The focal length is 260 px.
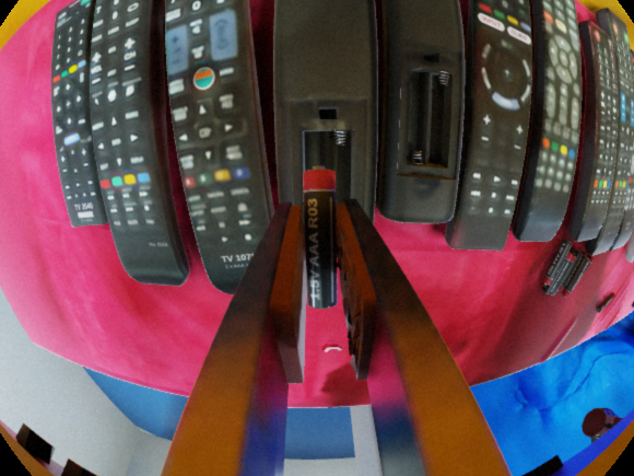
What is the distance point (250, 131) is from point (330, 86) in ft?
0.132

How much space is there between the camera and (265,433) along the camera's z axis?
24mm

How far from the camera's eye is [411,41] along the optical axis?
0.088m

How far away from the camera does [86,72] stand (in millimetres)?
87

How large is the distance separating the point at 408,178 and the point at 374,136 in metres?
0.025

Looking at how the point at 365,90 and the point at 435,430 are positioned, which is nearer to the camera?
the point at 435,430

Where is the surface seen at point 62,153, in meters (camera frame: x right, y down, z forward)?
(-0.168, -0.054, 0.106)

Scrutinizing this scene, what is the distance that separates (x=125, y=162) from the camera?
109mm

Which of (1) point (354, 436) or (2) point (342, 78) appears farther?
(1) point (354, 436)

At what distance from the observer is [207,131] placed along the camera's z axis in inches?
4.17

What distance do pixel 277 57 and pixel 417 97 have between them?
69 millimetres

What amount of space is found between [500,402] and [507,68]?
155.1 cm

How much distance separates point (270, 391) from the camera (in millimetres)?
30

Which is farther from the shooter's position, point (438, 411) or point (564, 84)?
point (564, 84)

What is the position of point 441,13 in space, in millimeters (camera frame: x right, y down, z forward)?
(59, -105, 80)

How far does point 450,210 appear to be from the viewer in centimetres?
12.1

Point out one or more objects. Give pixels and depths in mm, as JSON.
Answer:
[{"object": "long black remote", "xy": [119, 99], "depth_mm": 94}]

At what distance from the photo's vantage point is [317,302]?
76mm
